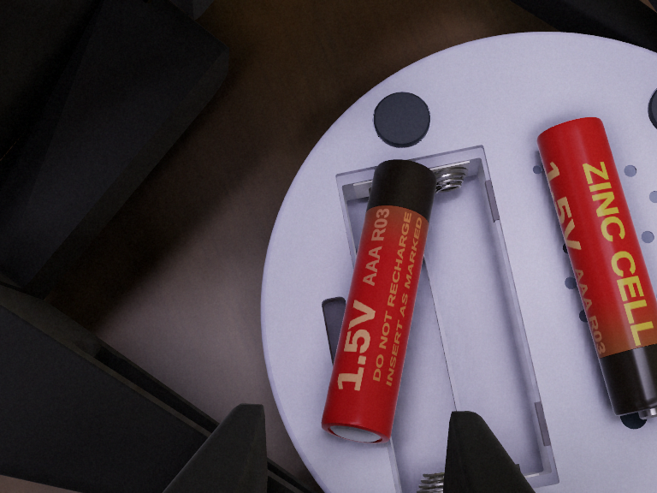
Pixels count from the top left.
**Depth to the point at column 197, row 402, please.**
190 millimeters.

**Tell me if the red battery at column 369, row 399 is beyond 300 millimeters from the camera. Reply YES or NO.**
NO.

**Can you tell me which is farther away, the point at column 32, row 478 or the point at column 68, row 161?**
The point at column 68, row 161.

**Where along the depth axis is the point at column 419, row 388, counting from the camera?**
158 millimeters.

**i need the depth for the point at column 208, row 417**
156 millimeters.

